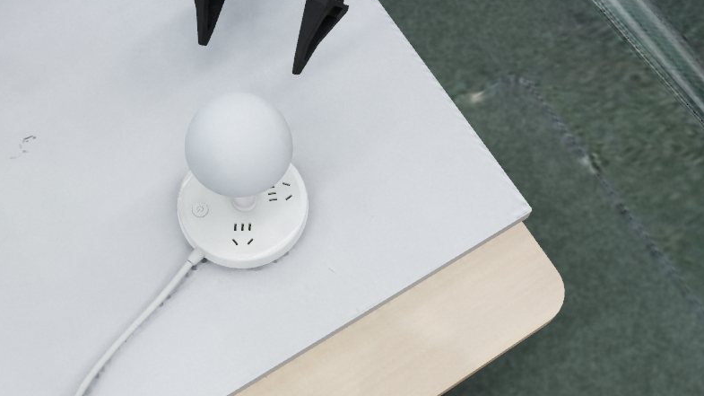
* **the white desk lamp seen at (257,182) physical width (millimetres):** 110
